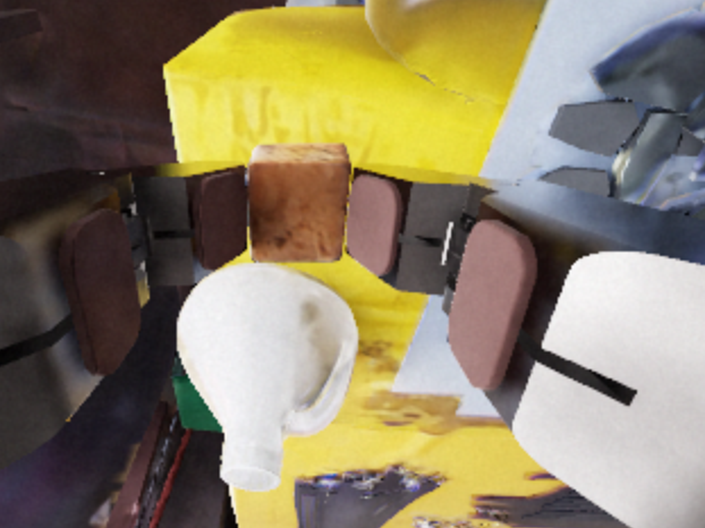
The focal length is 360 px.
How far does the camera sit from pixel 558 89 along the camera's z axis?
233 millimetres

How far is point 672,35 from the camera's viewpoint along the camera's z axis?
0.711 ft

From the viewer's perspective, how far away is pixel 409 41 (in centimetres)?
23.4

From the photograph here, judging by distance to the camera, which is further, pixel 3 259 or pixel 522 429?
pixel 522 429

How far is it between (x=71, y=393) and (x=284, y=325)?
21.5 centimetres

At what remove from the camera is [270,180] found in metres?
0.129

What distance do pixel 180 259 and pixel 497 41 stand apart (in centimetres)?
21.2

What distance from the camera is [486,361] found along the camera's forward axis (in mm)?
69

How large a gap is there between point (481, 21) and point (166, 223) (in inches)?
8.04

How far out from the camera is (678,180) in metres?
0.280

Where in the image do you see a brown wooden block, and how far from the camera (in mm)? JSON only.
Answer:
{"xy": [284, 207], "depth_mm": 135}

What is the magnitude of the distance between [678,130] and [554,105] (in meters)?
0.070

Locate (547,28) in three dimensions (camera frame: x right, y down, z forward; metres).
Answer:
(0.089, -0.115, 0.216)

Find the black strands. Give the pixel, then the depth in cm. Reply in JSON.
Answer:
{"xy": [347, 522], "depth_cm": 66.4}

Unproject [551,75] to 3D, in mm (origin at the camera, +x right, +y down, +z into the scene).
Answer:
(97, -97, 229)

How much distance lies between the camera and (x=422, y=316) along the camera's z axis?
34.0 centimetres

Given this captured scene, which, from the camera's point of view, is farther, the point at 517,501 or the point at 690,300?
the point at 517,501

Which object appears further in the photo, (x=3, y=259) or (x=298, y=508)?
(x=298, y=508)

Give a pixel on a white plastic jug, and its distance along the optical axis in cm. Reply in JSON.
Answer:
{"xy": [264, 377], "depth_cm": 25.3}

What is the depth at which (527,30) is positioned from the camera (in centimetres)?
22.6
